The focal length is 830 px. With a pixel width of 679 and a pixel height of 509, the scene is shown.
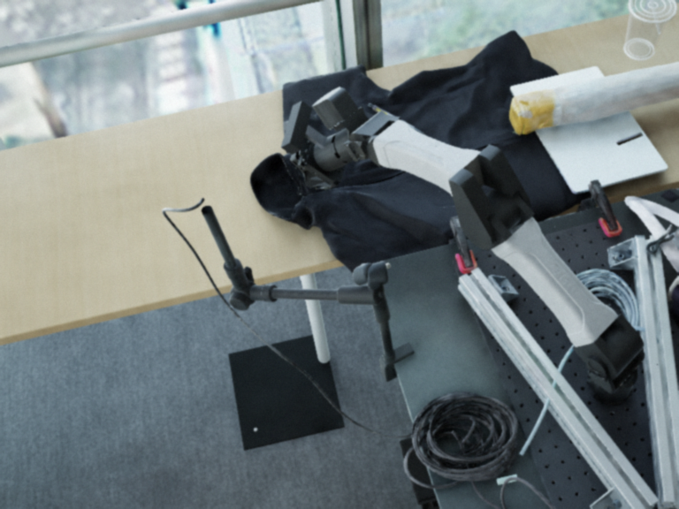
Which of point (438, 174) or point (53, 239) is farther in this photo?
point (53, 239)

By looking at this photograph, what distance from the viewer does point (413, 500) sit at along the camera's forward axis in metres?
1.996

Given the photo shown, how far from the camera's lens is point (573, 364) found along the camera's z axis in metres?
1.336

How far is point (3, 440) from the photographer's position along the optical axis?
7.068 ft

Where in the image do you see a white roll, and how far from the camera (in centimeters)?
(557,101), 160.0 centimeters

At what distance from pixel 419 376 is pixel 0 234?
0.879 m

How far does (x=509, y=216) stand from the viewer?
121.5 centimetres

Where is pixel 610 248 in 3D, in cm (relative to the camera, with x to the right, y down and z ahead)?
(46.8, -1.0, 143.7)

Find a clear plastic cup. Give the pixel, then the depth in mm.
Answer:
(651, 34), 1691 mm

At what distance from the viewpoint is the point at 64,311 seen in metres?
1.535

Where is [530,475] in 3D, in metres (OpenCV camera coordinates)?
(0.288, 0.333, 1.254)

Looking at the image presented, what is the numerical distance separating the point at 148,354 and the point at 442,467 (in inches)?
48.09

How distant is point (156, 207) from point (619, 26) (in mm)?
1068

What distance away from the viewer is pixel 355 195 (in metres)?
1.589

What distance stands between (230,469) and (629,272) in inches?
44.22

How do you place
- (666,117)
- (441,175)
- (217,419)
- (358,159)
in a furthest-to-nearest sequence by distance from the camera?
(217,419) → (666,117) → (358,159) → (441,175)

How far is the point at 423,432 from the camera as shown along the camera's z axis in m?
1.296

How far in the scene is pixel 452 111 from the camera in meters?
1.688
